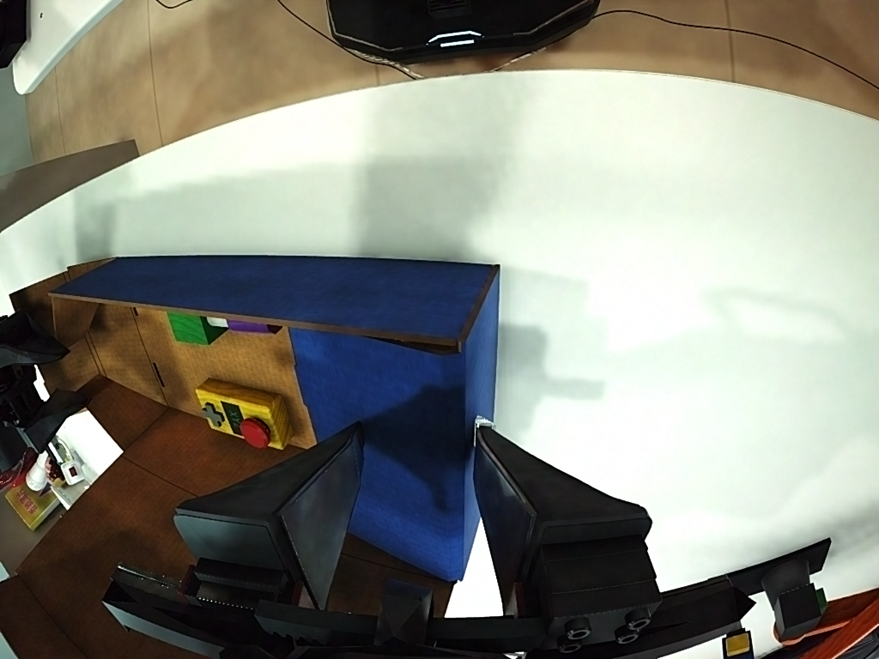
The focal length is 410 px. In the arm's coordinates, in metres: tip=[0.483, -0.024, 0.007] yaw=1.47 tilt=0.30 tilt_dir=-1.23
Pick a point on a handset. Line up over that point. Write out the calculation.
Handset: pixel (254, 413)
Going straight down, the gripper lands at: (454, 357)
Gap right in the image ~ -0.127 m
Gap up in the image ~ -0.056 m
Image right, in the arm's axes = (cos(yaw), sin(yaw)) = (cos(1.47), sin(1.47)) = (0.101, 0.995)
Image up, in the arm's axes = (-sin(yaw), cos(yaw)) = (-0.995, 0.101)
Move = gap right * image right + gap up * image up = -0.127 * (0.101, 0.995) + (-0.056) * (-0.995, 0.101) = (0.043, -0.132) m
New position = tip + move = (0.483, -0.024) + (0.043, -0.132) = (0.526, -0.156) m
Length of the move = sqrt(0.043**2 + (-0.132)**2) = 0.139 m
Lined up already (within 0.02 m)? 0.139 >= 0.02, so no
